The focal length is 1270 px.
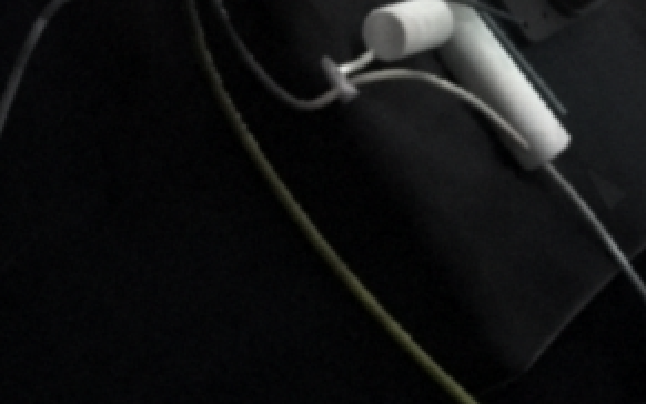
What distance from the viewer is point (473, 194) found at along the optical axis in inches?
33.00

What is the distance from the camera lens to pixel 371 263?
2.662ft

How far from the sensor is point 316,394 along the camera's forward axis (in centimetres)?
87.1

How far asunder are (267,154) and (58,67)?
16.7cm

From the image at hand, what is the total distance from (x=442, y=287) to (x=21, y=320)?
14.26 inches

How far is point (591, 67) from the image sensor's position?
1043 millimetres

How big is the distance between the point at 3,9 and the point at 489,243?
36.5 centimetres

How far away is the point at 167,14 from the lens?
815 millimetres

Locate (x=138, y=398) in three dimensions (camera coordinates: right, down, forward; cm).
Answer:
(-13.7, 14.6, 94.6)

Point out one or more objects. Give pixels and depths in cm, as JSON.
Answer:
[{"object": "yellow cable", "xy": [334, 263], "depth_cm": 78.1}]

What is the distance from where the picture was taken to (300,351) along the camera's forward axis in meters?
0.858

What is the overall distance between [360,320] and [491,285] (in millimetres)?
87

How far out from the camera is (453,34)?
2.821ft

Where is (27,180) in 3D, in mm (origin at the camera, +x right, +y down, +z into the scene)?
(-216, -15, 918)

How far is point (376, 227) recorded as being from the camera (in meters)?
0.800
